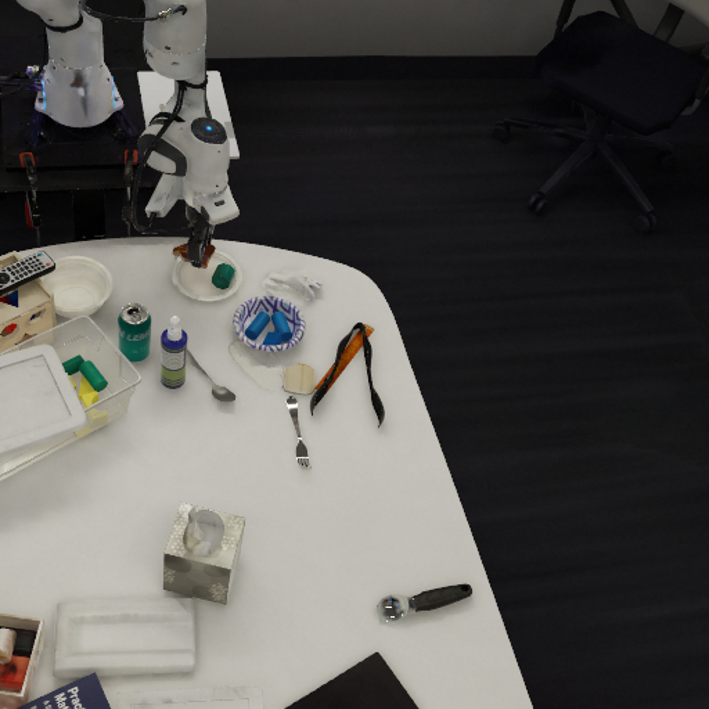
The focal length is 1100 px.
est. distance the chair @ x=612, y=82 to the grey patterned tissue box @ x=193, y=539 (metres): 2.34
breadth of the white tray (metres): 0.12
the green soda can @ x=135, y=346 distance to camera (metres): 2.17
the white tray span (metres): 0.23
the grey patterned tissue box @ x=193, y=539 width (metres): 0.13
